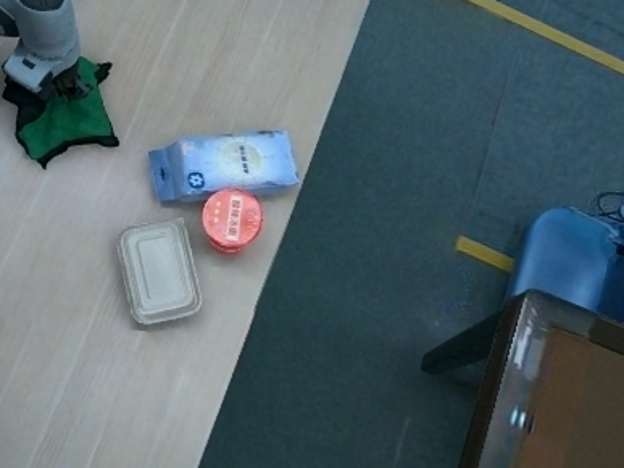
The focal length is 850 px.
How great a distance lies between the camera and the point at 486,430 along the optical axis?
5.136 feet

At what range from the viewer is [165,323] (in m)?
1.557

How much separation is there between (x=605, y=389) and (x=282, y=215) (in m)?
0.712

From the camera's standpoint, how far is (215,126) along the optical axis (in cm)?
169.5

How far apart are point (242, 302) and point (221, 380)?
0.492 ft

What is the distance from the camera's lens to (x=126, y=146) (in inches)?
64.96

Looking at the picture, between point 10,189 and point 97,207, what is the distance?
0.158 m

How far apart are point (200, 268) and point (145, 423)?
0.300m

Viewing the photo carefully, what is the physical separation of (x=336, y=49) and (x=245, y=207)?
0.457 m

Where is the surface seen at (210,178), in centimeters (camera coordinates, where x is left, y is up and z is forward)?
(18.8, 10.3, 158.8)

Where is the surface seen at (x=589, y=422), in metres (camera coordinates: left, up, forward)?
(-0.530, -0.359, 1.597)

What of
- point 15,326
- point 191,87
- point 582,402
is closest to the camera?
point 15,326

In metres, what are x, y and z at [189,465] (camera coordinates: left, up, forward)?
(0.215, -0.407, 1.488)

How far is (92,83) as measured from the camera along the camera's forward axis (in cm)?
165.6

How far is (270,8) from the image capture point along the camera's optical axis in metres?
1.799

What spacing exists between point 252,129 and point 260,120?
0.028 meters

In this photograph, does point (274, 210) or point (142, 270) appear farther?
point (274, 210)

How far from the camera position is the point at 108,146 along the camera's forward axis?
1.637 m

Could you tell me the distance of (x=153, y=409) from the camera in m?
1.507

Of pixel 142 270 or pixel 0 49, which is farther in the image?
pixel 0 49

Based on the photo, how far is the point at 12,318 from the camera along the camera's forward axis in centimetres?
151.4

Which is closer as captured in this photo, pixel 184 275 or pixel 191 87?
pixel 184 275

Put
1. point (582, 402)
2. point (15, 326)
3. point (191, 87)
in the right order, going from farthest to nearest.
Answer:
1. point (191, 87)
2. point (582, 402)
3. point (15, 326)
